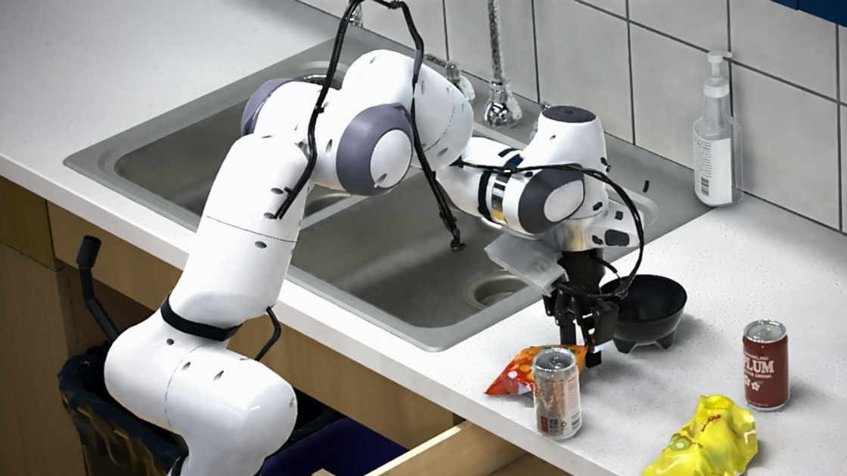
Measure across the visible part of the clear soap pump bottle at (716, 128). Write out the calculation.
Actual size: about 22.8 cm
Opposite edges: (714, 50), (719, 206)
Size in pixels = sqrt((719 - 714)^2 + (206 - 50)^2) = 156 px
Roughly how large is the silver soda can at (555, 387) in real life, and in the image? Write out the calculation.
Actual size: about 11.4 cm
Opposite edges: (553, 348), (559, 438)
Size in pixels = sqrt((559 - 553)^2 + (438 - 348)^2) = 90 px
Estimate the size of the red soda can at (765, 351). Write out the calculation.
Actual size: about 11.5 cm
Opposite edges: (764, 319), (767, 410)
Size in pixels = sqrt((767 - 764)^2 + (410 - 319)^2) = 91 px
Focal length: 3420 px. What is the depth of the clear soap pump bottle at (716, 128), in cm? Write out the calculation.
Depth = focal length * actual size / size in pixels = 3420 * 22.8 / 156 = 499.8 cm
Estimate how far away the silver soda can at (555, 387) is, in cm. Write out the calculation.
Depth = focal length * actual size / size in pixels = 3420 * 11.4 / 90 = 433.2 cm
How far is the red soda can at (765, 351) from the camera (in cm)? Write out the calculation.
Depth = focal length * actual size / size in pixels = 3420 * 11.5 / 91 = 432.2 cm
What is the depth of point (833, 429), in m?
4.279
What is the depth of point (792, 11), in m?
4.608
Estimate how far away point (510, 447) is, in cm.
453.6
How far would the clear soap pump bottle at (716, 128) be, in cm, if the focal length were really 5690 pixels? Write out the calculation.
Depth = focal length * actual size / size in pixels = 5690 * 22.8 / 156 = 831.6 cm
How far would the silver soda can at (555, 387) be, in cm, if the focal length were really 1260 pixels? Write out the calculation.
Depth = focal length * actual size / size in pixels = 1260 * 11.4 / 90 = 159.6 cm
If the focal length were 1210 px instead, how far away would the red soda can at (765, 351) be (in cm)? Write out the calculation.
Depth = focal length * actual size / size in pixels = 1210 * 11.5 / 91 = 152.9 cm
